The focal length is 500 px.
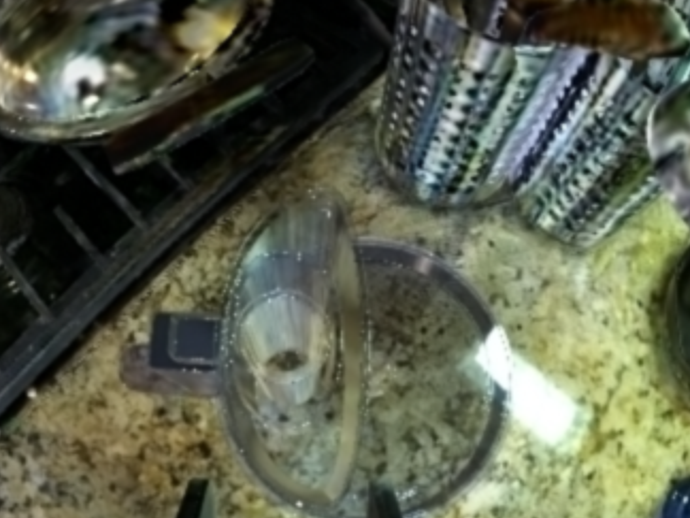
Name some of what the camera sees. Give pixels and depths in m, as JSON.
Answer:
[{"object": "stove grate", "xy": [235, 167], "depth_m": 0.378}, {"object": "shiny domed pan lid", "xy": [71, 47], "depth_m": 0.290}, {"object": "food processor attachment", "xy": [307, 397], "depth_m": 0.202}]

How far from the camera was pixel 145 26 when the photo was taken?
0.989ft

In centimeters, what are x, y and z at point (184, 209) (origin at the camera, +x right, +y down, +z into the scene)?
(-12.0, -3.6, 36.1)

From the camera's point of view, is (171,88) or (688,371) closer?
(171,88)

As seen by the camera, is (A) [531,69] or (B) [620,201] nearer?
(A) [531,69]

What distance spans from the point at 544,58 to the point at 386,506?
23.4 cm

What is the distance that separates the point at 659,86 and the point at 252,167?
1.010 ft

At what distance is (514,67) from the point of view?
0.25 meters

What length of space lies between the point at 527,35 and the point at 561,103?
7.2cm

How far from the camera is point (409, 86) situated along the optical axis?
30.8 centimetres

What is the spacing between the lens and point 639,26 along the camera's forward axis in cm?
20.1

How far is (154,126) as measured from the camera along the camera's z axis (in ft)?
0.84

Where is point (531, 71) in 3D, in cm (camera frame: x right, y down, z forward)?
(10.6, -10.3, 25.5)

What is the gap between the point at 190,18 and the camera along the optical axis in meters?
0.31

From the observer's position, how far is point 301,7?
457 millimetres

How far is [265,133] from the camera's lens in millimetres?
393

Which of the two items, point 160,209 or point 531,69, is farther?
point 160,209

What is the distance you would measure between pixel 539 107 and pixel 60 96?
0.32 metres
